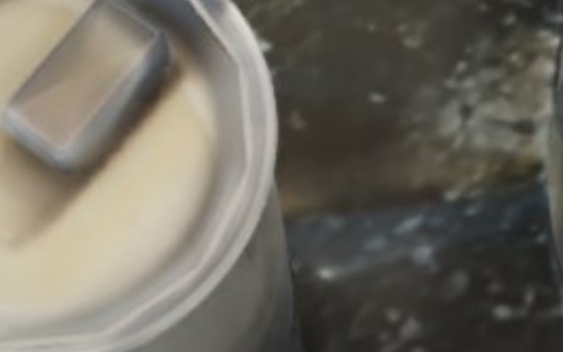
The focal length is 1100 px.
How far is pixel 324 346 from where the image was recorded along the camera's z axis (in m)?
0.430

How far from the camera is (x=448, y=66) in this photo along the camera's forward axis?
0.467 m

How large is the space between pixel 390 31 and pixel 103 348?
0.998 ft

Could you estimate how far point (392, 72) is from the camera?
466mm

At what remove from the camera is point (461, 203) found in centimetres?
44.8

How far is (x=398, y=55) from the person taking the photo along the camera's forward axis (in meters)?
0.469

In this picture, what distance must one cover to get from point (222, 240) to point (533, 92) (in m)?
0.290

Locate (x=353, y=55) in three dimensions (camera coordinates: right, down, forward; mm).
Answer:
(31, -51, 469)

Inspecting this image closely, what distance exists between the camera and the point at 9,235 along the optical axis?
209mm

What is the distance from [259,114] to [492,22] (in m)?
0.287

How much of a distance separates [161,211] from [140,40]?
33 millimetres

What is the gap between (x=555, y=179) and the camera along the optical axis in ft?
1.986

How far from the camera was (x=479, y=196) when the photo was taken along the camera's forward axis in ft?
1.471

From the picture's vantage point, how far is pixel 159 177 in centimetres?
21.2

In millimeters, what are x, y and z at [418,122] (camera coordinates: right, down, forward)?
(57, -22, 459)

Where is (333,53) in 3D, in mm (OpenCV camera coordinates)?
(22, -52, 470)

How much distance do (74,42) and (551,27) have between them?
306mm
